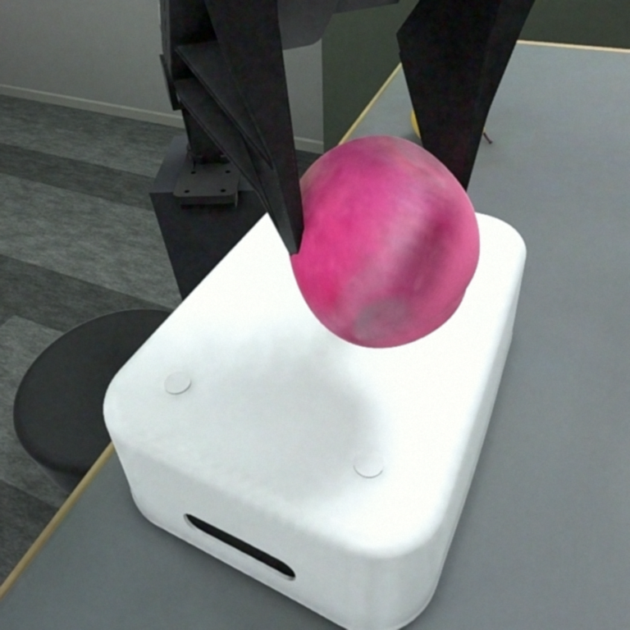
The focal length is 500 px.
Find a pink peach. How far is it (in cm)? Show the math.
Position in the image: (382, 293)
Edges: (370, 347), (401, 138)
Size in the image = √((401 − 370)² + (347 − 138)²) = 211 px
Physical size ≈ 7.3 cm
Depth = focal length × physical size / size in the image = 500 × 7.3 / 211 = 17.3 cm
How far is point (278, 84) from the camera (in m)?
0.140
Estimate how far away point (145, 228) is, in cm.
186.0
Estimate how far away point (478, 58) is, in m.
0.164
